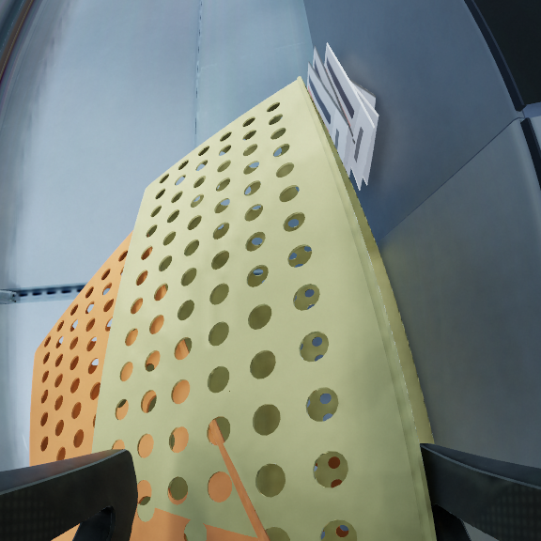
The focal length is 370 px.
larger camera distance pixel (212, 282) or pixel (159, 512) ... pixel (212, 282)
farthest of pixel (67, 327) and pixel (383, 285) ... pixel (383, 285)
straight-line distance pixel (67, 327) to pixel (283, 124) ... 15.9cm
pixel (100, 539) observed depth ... 5.1cm
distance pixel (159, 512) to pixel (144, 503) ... 5.6cm
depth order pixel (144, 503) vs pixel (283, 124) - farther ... pixel (283, 124)
